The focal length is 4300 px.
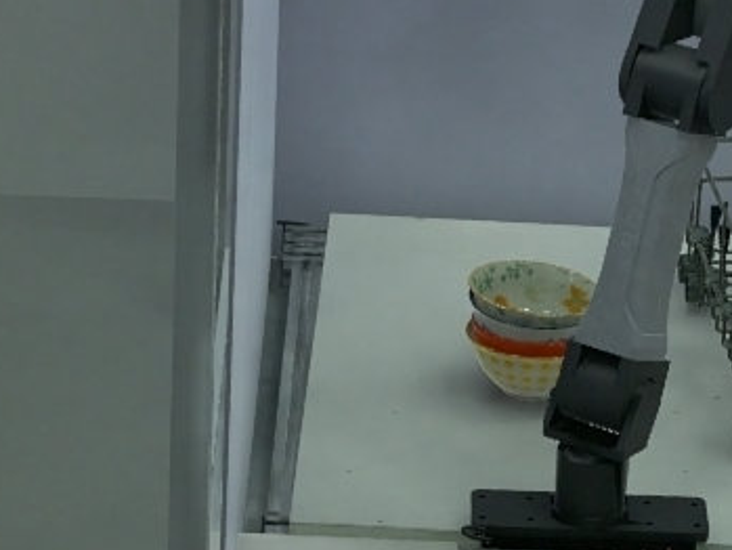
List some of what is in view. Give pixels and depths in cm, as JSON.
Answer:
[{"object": "red bowl", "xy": [552, 349], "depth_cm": 382.7}, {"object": "grey wire dish rack", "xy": [701, 273], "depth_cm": 407.5}]

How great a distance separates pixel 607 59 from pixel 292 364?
1.604ft

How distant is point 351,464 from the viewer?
12.265 ft

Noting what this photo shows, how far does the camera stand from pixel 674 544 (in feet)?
11.794

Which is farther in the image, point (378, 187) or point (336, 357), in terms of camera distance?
point (378, 187)

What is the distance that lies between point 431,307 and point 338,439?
0.315 m

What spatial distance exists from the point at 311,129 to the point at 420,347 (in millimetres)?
361

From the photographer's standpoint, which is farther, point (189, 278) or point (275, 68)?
point (275, 68)

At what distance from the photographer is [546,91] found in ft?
13.890

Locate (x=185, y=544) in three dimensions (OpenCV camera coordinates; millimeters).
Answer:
(-134, 201, 3204)

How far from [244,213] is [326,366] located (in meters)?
0.599

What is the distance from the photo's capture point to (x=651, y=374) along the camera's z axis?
11.726 feet

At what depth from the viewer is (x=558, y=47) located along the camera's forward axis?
4.216m

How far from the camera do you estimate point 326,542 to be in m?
3.583

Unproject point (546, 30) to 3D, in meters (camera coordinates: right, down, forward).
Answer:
(0.177, -0.239, 4.209)

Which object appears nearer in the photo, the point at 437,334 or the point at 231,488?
the point at 231,488

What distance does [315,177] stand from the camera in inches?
168.17

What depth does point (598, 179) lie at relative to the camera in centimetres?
426.9
